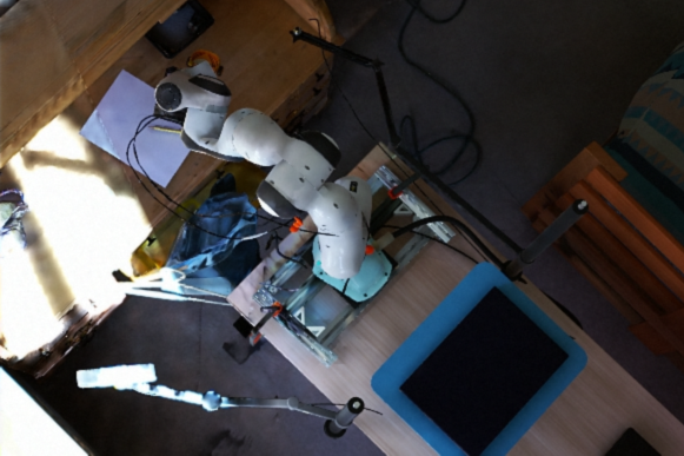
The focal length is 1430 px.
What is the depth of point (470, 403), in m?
3.583
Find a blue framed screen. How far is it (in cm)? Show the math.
Pixel: (487, 381)
Edge pixels: (435, 425), (532, 321)
Apparent span = sqrt((532 - 435)**2 + (425 - 321)**2) = 142 px
Real span ~ 36.1 cm
Distance from the camera = focal length * real span / apparent span = 1430 * 36.1 / 142 = 363.5 cm
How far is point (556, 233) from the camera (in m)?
3.282
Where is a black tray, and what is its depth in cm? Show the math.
Pixel: (170, 28)
Edge pixels: (156, 48), (204, 7)
Apparent span = sqrt((204 - 156)**2 + (48 - 7)**2) = 63 px
Real span ~ 17.5 cm
Distance from the camera = focal length * real span / apparent span = 1430 * 17.5 / 63 = 397.2 cm
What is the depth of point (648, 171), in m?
4.143
